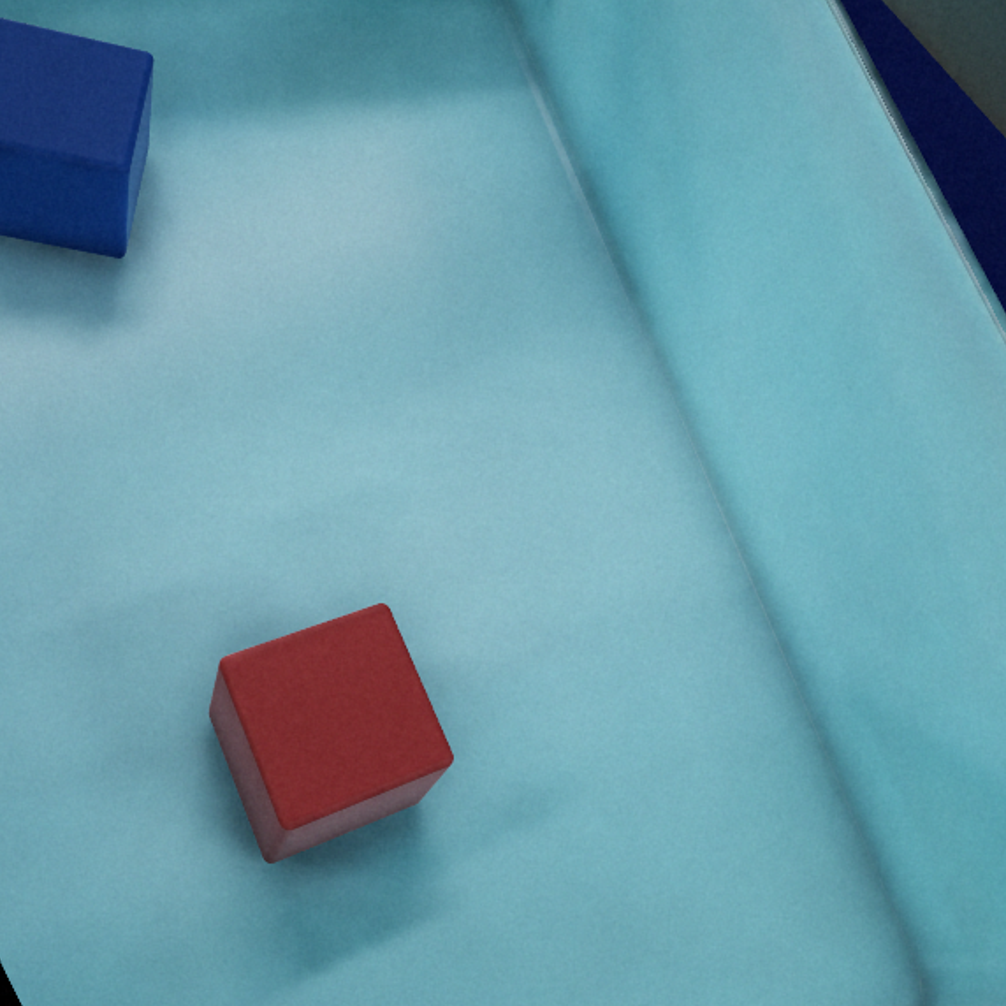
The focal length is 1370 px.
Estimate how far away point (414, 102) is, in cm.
36.0
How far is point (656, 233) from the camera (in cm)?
33.8
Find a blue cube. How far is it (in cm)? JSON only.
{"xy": [60, 109], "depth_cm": 28.8}
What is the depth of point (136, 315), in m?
0.311
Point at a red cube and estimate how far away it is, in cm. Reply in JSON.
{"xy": [335, 692], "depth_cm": 25.1}
